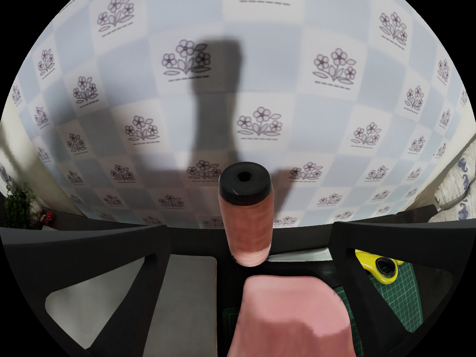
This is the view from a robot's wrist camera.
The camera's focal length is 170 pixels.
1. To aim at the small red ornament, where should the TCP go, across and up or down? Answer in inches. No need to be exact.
Aiming the tool tip at the small red ornament without moving forward requires 16 in to the left and 3 in down.
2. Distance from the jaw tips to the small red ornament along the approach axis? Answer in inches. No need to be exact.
The along-axis distance from the fingertips to the small red ornament works out to 4 in.
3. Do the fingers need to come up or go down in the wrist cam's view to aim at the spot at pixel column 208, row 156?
Going by the hand-eye camera, the hand must shift toward the spot at pixel column 208, row 156 up.
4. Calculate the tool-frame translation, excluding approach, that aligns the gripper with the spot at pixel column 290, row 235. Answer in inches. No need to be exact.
Aligning the claw with the spot at pixel column 290, row 235 in gripper coordinates takes 2 in to the right and 3 in down.
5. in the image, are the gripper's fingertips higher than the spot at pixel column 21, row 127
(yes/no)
No.
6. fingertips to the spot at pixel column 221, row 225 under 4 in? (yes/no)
no
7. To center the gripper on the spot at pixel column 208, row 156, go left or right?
The side of the gripper that the spot at pixel column 208, row 156 is on is the left.
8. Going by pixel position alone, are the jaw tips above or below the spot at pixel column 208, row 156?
The jaw tips appear below the spot at pixel column 208, row 156 in the camera image.
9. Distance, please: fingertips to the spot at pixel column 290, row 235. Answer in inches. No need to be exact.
The separation between the fingertips and the spot at pixel column 290, row 235 measures 6 in.
